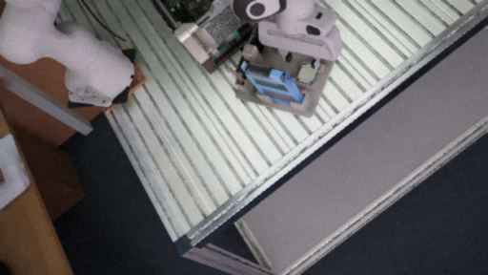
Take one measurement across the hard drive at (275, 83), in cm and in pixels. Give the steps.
True size ~ 12.6 cm
Opposite edges: (247, 77), (301, 90)
Size in the image = sqrt((301 - 247)**2 + (90 - 77)**2) = 56 px
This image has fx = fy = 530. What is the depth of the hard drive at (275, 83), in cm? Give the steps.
Distance = focal length * true size / size in the image = 530 * 12.6 / 56 = 119.2 cm
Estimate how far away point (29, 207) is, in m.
1.595
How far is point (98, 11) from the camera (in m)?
1.712
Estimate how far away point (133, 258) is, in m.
2.274
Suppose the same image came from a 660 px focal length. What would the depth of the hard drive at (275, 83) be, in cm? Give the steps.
Distance = focal length * true size / size in the image = 660 * 12.6 / 56 = 148.5 cm
